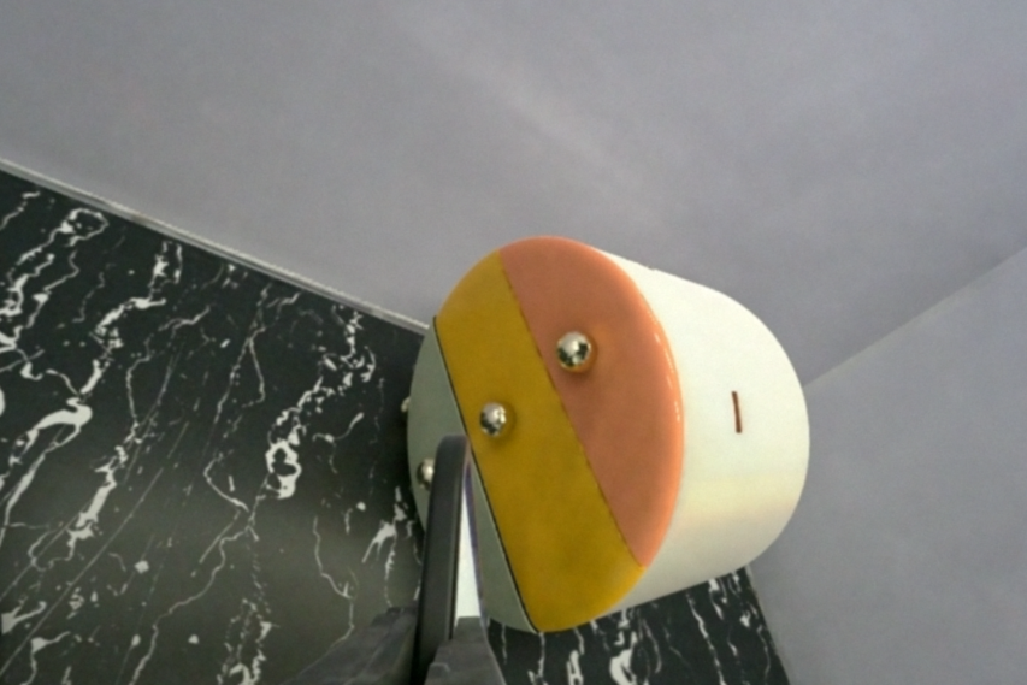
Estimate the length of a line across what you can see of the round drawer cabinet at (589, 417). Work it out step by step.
Actual size ≈ 26.9 cm
Endpoints: (411, 479), (784, 351)
Size in the image = √((784 - 411)² + (479 - 351)²) = 394 px
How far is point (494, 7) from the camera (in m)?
0.392
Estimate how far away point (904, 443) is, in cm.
58.8
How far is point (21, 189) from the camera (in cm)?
39.6
